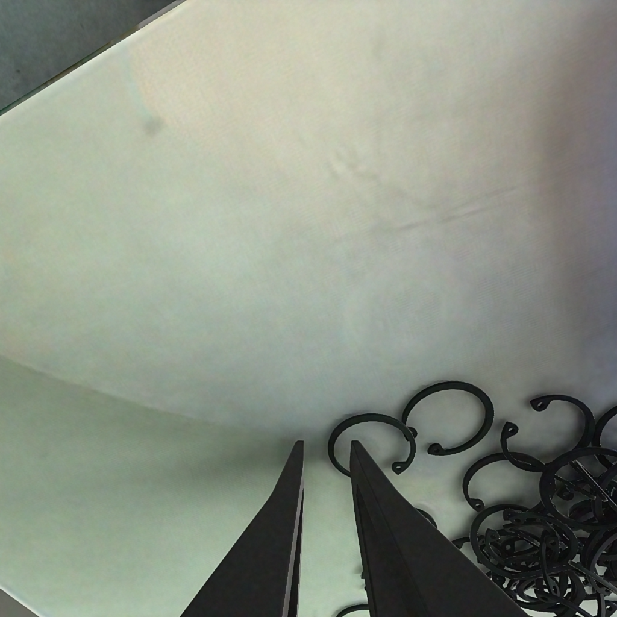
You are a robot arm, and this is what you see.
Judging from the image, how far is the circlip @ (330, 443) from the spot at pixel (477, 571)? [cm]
6.5 centimeters
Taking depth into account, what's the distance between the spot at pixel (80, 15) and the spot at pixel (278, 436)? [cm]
103.9 centimeters
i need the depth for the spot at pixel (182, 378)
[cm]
10.4 centimeters
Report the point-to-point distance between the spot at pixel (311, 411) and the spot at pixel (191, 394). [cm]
4.9 centimeters
